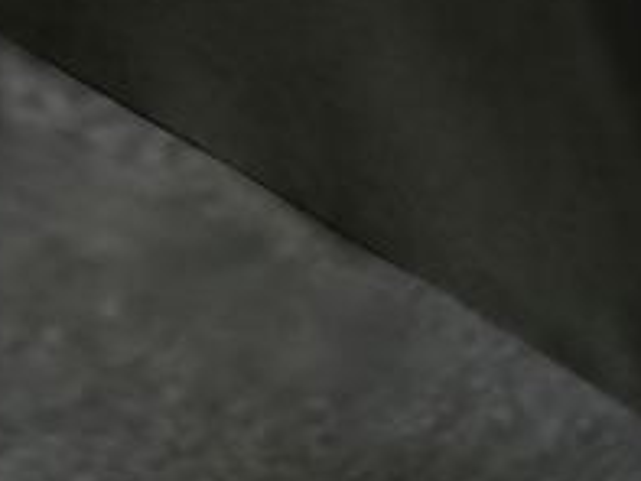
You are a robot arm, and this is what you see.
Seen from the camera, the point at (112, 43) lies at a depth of 12cm.
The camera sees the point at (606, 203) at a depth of 19cm.
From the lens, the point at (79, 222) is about 13cm away.
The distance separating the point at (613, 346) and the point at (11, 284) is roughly 8cm.
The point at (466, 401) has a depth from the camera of 15cm.
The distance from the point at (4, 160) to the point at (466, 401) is 7cm.
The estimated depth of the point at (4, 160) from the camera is 12cm.
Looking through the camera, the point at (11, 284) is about 13cm away.
